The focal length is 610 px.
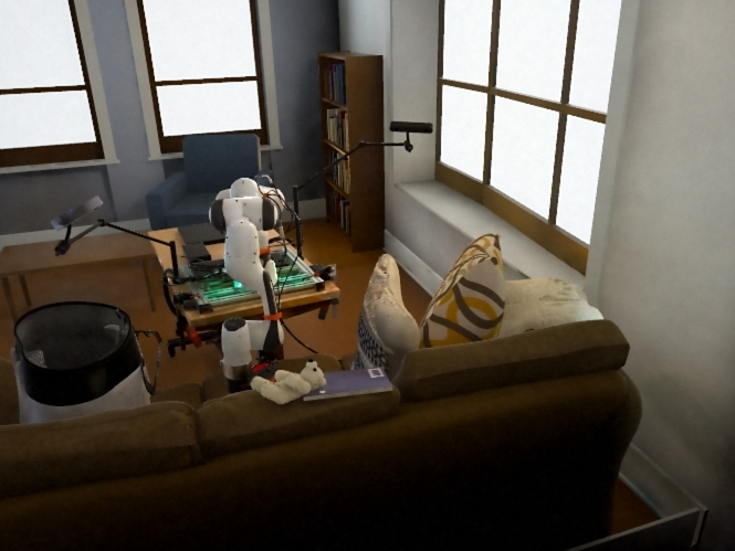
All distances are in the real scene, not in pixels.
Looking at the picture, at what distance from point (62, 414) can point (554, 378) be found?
136.8 cm

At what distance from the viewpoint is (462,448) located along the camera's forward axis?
1654 millimetres

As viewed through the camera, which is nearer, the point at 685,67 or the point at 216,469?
the point at 216,469

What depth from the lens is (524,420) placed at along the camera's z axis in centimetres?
168.3

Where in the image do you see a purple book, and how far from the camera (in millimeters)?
[338, 388], 1568 millimeters

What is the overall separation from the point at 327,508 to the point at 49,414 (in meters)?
0.792

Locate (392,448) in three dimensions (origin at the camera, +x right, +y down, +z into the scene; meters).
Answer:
(0.067, 0.455, 1.582)

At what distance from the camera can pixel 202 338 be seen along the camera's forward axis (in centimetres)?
344.0

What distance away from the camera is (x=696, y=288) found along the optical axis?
1996mm

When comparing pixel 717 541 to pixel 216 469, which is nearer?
pixel 216 469

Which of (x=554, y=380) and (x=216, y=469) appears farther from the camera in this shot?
(x=554, y=380)

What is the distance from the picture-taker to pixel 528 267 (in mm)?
3012

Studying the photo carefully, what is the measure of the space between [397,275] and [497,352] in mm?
642

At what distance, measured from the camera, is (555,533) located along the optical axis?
6.236ft

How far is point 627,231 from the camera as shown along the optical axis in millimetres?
2276

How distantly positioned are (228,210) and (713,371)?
64.94 inches

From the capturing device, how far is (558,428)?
1.735 m

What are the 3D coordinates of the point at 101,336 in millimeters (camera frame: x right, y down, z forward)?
(-845, 193, 1920)

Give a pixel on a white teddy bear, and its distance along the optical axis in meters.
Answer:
(281, 390), 1.503 meters
